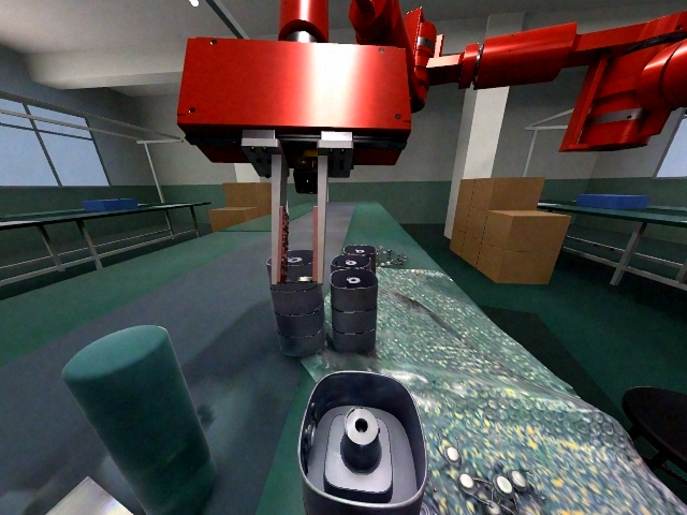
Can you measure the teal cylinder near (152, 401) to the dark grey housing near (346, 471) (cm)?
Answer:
They're about 14.5cm apart.
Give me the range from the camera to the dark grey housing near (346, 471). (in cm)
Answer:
14.1cm from the camera.
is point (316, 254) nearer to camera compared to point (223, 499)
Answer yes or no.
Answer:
Yes
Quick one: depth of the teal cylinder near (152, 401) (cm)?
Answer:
The depth is 14.7cm.
